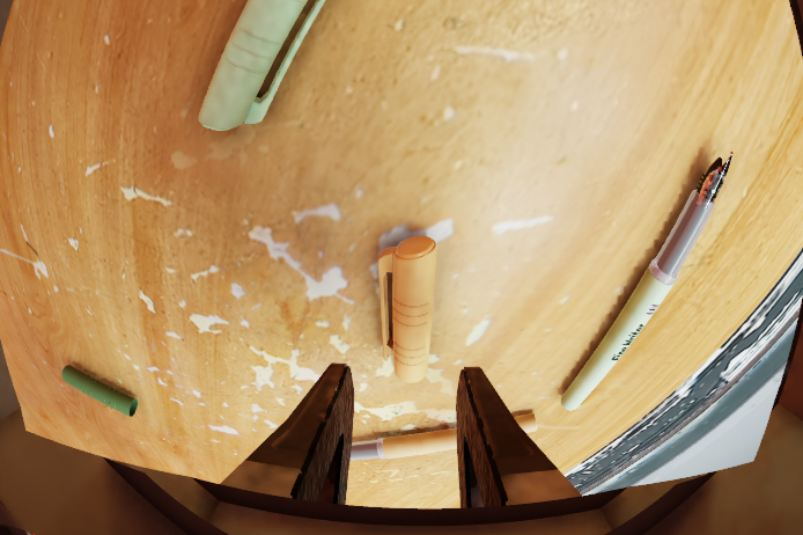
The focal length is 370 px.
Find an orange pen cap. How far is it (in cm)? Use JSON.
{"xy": [409, 278], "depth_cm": 10.6}
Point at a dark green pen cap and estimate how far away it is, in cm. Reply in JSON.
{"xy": [120, 397], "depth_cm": 16.7}
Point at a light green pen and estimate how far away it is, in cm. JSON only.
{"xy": [693, 221], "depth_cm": 9.7}
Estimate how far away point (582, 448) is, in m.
0.202
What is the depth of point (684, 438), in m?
0.214
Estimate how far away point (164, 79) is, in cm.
8.1
